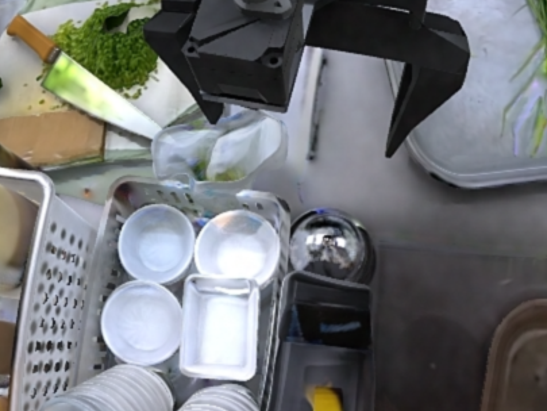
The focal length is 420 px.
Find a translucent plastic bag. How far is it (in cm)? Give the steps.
Position in the image: (215, 157)
Opposite edges: (156, 179), (287, 147)
Apparent size = √((287 − 156)² + (179 − 147)²) = 135 px
Actual size ≈ 11.2 cm
Distance from the camera = focal length × actual size / apparent size = 420 × 11.2 / 135 = 34.8 cm
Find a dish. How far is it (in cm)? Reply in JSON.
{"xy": [128, 329], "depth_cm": 33.9}
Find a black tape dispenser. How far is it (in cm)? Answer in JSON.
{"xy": [330, 322], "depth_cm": 27.3}
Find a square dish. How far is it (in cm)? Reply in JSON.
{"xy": [222, 317], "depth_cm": 32.9}
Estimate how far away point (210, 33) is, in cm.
10.0
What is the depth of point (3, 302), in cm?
37.7
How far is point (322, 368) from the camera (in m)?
0.27
